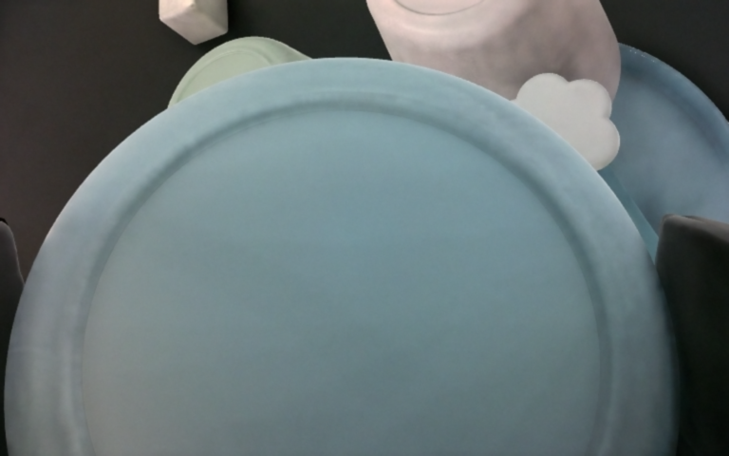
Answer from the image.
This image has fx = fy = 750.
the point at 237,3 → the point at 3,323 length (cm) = 39.7
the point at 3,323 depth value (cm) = 6.8
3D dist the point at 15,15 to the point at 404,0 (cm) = 43.2
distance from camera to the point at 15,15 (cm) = 53.8
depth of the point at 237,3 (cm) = 43.7
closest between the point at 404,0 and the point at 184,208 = point at 184,208
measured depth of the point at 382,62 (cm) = 6.8
